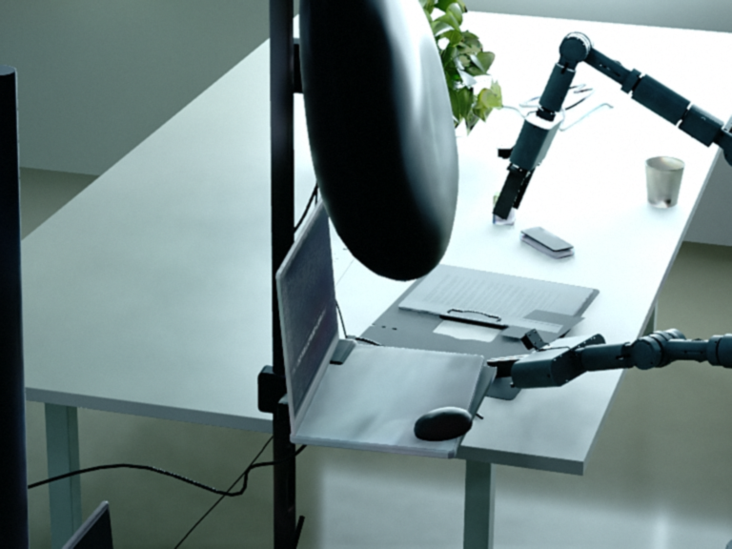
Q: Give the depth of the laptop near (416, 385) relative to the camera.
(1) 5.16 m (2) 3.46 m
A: 2
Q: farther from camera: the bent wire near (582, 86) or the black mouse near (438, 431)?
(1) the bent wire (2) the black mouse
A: 1
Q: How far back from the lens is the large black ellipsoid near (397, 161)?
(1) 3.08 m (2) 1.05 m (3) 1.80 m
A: 1
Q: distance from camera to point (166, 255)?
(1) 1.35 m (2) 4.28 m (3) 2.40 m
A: 2
